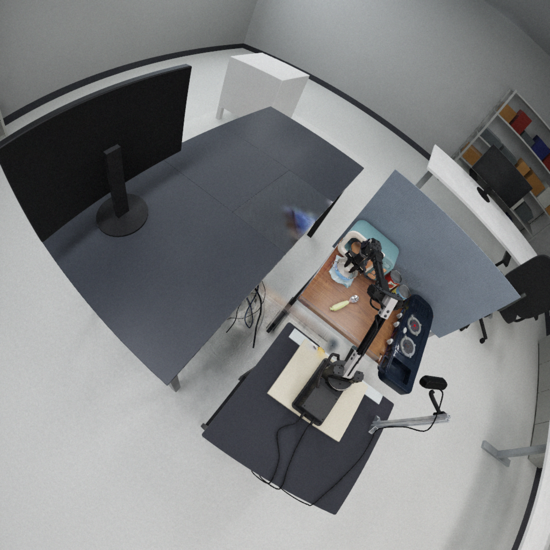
Input: What's the camera-distance offset of the point at [471, 204] beyond the dark blue toy stove at [391, 369]?
Output: Depth difference is 0.94 m.
Input: The point at [100, 122] is it farther from camera than the point at [310, 146]?
Output: No
Input: does the camera sit more than 0.7 m from the point at [538, 274]
Output: Yes
Input: Distance from the dark blue toy stove at [391, 369] to the point at [100, 122]?
Output: They're about 1.25 m apart.
Input: Out of the point at [194, 449] and the point at [400, 438], which one is the farther away?
Output: The point at [400, 438] sits farther back.
Input: What is the Euclidean distance between the point at [471, 204] and the point at [400, 438]?
Output: About 1.94 m apart.
